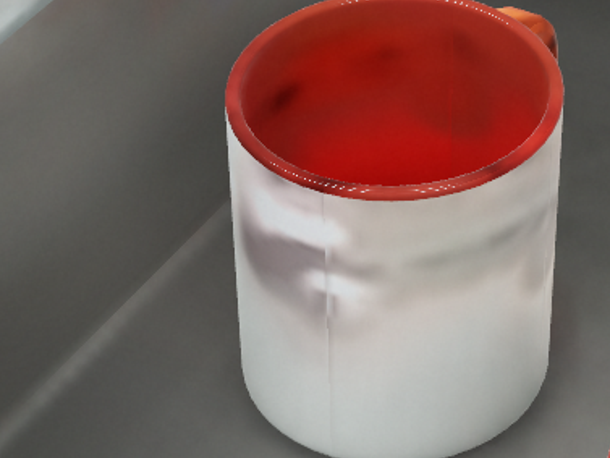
Q: Guess how far the mug located at column 460, row 131 is from the lens. Answer in cm.
A: 63.1 centimeters.
Q: Where along the depth axis is the spot at pixel column 408, row 377, counting from the camera? Answer in cm.
A: The camera is 58.7 centimeters from the spot at pixel column 408, row 377.
Q: What's the distance to the spot at pixel column 334, row 25 from the camera position? Answer in cm.
A: I'd estimate 60.8 centimeters.
Q: How far from the camera would you say the spot at pixel column 387, row 227 is? Answer in cm.
A: Depth: 55.4 centimeters.
Q: So how far away from us is the spot at pixel column 313, row 408 in this picture? Answer in cm.
A: The spot at pixel column 313, row 408 sits about 60.2 centimeters away.
Q: Estimate, in the real 3D scene, the distance from the mug located at column 460, row 131 to the spot at pixel column 421, row 262. Answer in cm.
A: Just about 7.8 centimeters.
Q: Is the gap between the camera and the spot at pixel column 534, row 290 smaller than 86 centimeters? Return a boolean.
A: true
